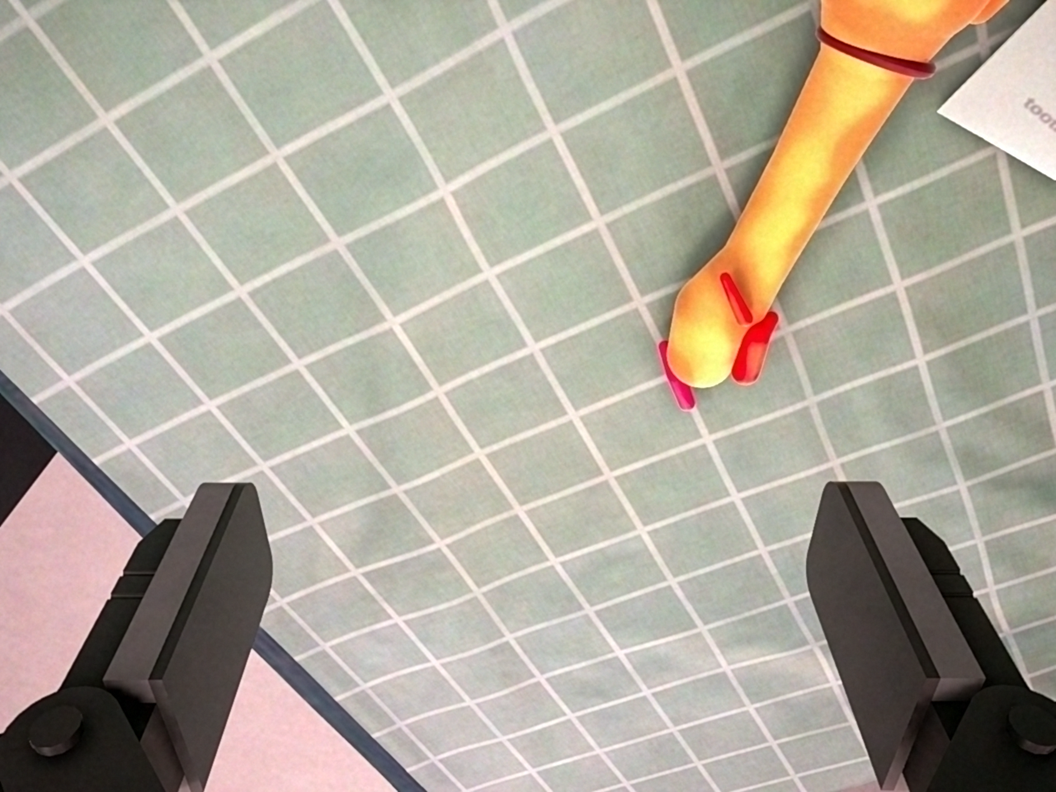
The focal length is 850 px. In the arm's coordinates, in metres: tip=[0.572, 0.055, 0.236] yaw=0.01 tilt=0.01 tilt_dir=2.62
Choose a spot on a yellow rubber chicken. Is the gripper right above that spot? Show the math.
Yellow rubber chicken: pixel (759, 251)
Going straight down, the gripper lands at: (538, 129)
Offset right in the image ≈ 0.078 m
Offset up in the image ≈ -0.034 m
Image right, in the arm's axes = (cos(yaw), sin(yaw)) = (cos(0.01), sin(0.01)) = (1.000, 0.010)
Image up, in the arm's axes = (-sin(yaw), cos(yaw)) = (-0.010, 1.000)
Move = offset right · image right + offset up · image up = 0.078 · (1.000, 0.010) + (-0.034) · (-0.010, 1.000) = (0.078, -0.033) m
Goal = tip + move = (0.572, 0.055) + (0.078, -0.033) = (0.650, 0.022) m
Distance to move = √(0.078² + (-0.033)²) = 0.085 m
Lined up (within 0.02 m)? 0.085 ≥ 0.02, so no
